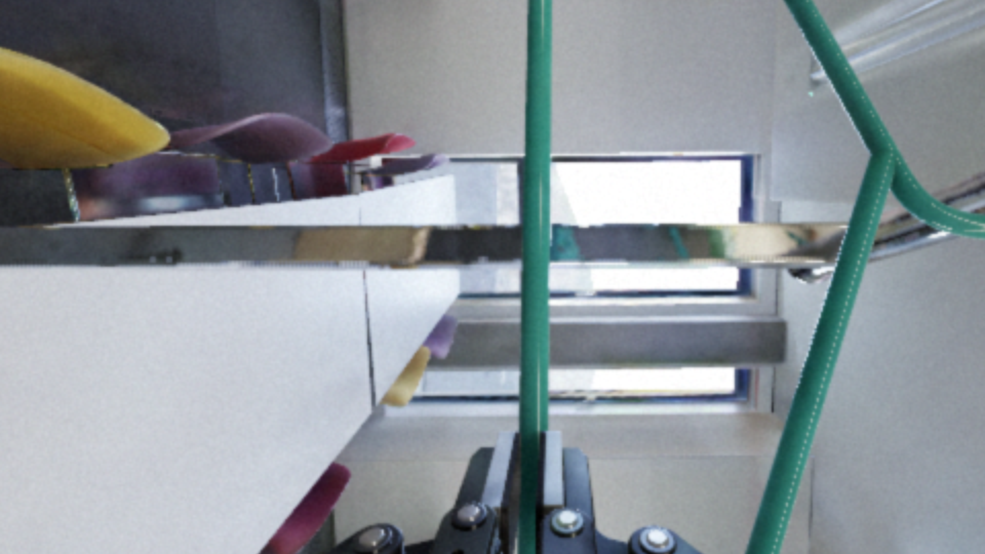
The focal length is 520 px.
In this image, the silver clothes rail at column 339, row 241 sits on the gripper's left.
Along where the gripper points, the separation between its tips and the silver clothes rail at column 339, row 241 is 6 in.
